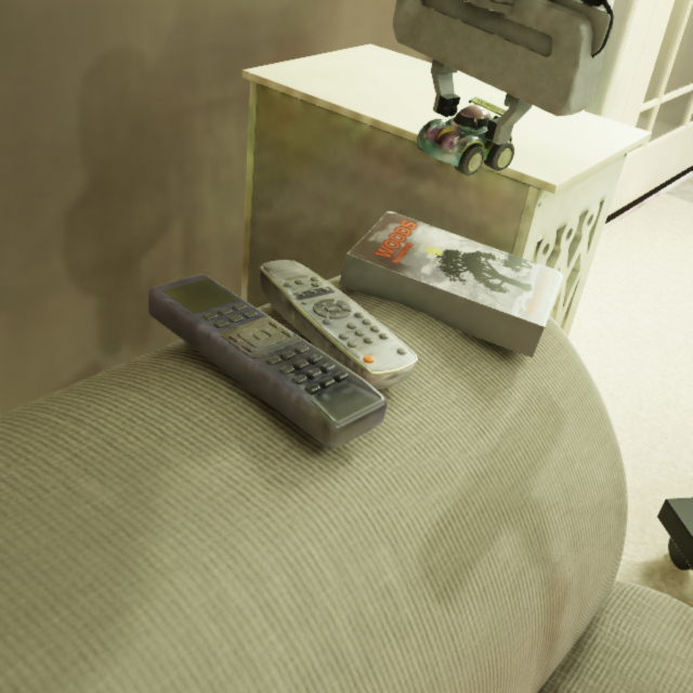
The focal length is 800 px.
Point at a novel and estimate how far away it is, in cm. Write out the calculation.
Position in the image: (430, 273)
Opposite edges: (356, 244), (548, 315)
Span in pixels = √((548 - 356)² + (315 - 244)²) = 205 px
True span ≈ 17.0 cm
Depth = focal length · true span / span in pixels = 800 · 17.0 / 205 = 66.3 cm
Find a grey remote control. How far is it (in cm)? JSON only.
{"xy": [325, 313], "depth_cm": 58.8}
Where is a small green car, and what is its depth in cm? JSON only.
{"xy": [470, 122], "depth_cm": 69.4}
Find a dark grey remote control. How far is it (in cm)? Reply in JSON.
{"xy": [340, 407], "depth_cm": 49.3}
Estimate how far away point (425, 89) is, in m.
0.980
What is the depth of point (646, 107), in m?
2.348
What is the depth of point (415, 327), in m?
0.637
